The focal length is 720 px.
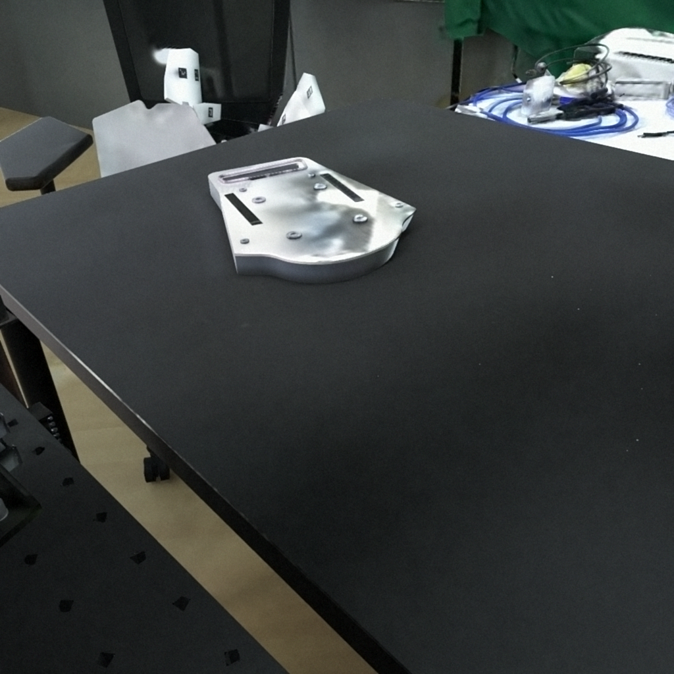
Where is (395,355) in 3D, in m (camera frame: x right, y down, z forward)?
(0.044, 0.014, 0.538)

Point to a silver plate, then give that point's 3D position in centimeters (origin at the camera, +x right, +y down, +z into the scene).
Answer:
(311,244), at (-2.3, -8.4, 65.8)

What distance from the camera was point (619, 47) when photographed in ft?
4.057

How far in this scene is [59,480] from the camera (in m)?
0.315

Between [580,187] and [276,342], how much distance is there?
427mm

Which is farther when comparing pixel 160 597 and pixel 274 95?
pixel 274 95

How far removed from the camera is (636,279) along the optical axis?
2.014ft

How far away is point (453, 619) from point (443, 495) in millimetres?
82

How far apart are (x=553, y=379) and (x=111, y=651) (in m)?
0.353

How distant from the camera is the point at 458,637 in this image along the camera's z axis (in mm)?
338

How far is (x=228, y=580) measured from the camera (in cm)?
127.6

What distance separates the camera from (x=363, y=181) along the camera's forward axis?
84.8cm

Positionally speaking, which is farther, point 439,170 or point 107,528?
point 439,170

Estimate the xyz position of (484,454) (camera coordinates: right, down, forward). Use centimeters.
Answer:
(9.1, 7.2, 44.2)

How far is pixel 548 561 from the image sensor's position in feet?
1.219

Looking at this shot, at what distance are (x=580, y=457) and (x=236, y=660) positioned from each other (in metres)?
0.266

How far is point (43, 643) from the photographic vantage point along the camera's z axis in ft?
0.808

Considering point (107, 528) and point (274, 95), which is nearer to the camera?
point (107, 528)
